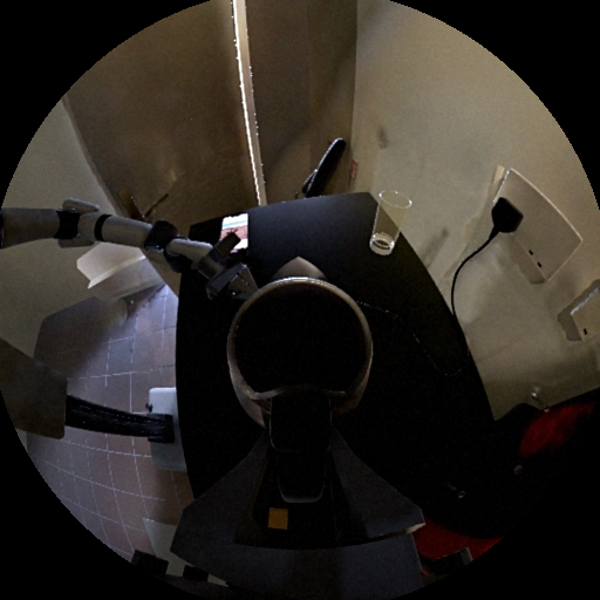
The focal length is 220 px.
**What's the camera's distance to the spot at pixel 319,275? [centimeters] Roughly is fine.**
15 cm

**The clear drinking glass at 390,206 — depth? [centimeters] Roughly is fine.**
36 cm

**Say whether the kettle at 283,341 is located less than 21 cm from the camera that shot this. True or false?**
true

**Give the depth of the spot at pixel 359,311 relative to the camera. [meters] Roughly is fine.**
0.12 m

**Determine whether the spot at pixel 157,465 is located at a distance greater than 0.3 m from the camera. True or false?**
true

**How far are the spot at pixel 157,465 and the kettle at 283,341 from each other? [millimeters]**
1274 mm

